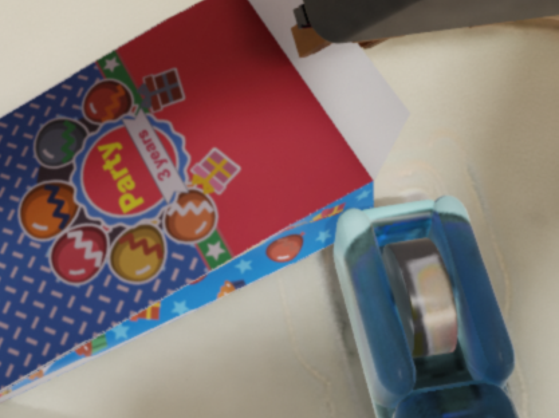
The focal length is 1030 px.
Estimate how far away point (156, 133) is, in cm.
47.1
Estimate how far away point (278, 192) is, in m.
0.439
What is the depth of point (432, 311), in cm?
39.4
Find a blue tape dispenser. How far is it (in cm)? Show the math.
Location: (430, 252)
Opposite edges: (364, 374), (509, 335)
Size in pixels = √((509 - 364)² + (374 - 335)²) = 150 px
True size ≈ 5.8 cm
Depth = focal length · true size / size in pixels = 1030 · 5.8 / 150 = 39.8 cm
